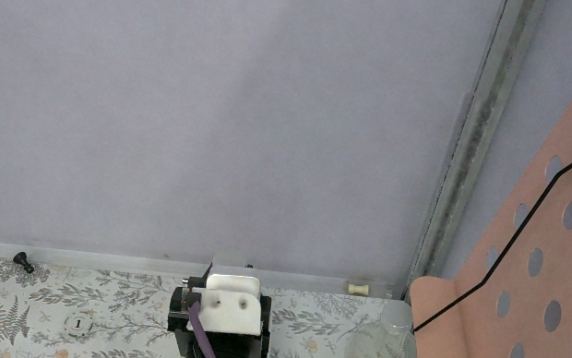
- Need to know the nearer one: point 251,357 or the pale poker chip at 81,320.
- It's point 251,357.
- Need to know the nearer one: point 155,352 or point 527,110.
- It's point 527,110.
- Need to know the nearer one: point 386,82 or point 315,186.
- It's point 386,82.
